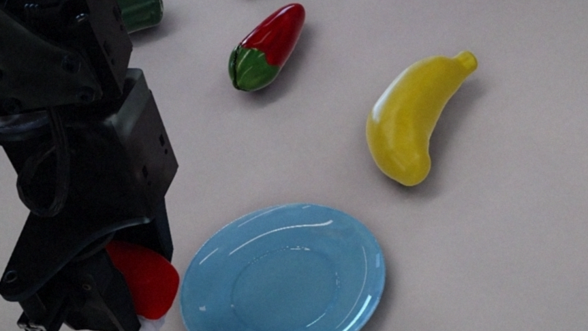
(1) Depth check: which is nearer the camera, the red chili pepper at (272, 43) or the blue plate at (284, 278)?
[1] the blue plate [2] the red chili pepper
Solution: 1
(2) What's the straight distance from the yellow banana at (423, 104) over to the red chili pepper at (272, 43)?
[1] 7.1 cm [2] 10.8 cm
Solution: 2
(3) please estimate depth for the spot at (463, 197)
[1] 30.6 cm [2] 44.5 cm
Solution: 2
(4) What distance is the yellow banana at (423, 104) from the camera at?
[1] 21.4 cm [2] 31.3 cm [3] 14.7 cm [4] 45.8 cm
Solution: 4
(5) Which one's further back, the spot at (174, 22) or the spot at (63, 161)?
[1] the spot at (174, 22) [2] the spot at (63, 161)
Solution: 1
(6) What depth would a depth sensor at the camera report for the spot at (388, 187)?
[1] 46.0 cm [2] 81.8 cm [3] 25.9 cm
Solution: 1
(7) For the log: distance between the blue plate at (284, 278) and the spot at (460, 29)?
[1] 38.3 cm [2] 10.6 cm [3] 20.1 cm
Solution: 3
